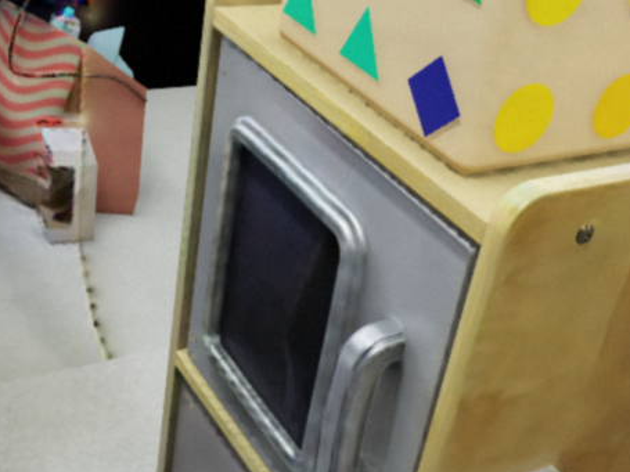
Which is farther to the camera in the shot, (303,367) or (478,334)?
(303,367)

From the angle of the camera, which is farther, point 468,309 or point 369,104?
point 369,104

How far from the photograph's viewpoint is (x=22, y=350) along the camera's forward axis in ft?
6.165

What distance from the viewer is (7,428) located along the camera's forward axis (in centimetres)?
170.7

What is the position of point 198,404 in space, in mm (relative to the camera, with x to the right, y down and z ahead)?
(-82, 120, 736)

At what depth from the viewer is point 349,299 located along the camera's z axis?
528mm

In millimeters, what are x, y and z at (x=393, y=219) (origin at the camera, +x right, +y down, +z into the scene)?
(37, -8, 489)

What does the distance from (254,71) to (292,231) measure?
0.311 feet

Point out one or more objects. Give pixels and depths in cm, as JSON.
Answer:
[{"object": "paper bag", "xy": [74, 72], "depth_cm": 211.8}, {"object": "small carton", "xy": [64, 184], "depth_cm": 212.6}]

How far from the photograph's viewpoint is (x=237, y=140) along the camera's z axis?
1.965 feet

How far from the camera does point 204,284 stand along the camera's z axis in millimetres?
691

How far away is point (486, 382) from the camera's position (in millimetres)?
474

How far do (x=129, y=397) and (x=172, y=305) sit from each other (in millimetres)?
295

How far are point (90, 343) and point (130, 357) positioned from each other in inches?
3.24

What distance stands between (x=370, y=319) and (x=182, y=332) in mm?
250

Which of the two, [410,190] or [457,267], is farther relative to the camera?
[410,190]

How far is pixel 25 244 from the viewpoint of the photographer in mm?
2173

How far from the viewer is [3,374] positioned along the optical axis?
1817 millimetres
